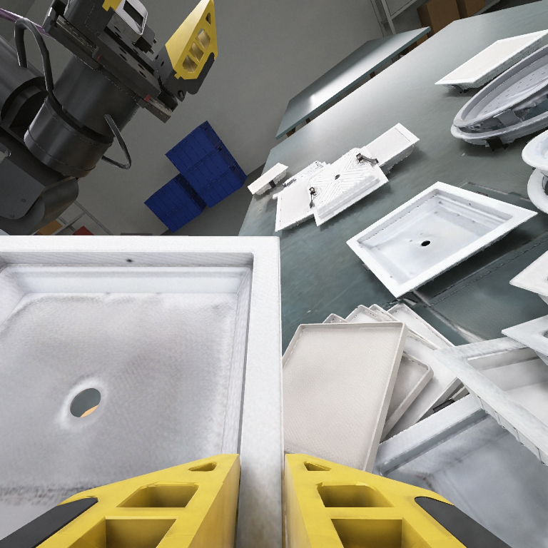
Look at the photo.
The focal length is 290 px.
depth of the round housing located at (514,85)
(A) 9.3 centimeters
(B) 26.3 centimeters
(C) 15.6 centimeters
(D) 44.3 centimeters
D

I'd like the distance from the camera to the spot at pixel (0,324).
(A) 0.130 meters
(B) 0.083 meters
A

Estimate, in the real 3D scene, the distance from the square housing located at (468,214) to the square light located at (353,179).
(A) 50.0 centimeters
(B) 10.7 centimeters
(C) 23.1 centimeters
C

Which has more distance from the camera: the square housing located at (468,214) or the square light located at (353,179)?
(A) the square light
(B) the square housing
A

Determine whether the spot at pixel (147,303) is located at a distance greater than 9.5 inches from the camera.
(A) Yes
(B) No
B

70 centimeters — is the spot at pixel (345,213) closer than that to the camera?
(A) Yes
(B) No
A

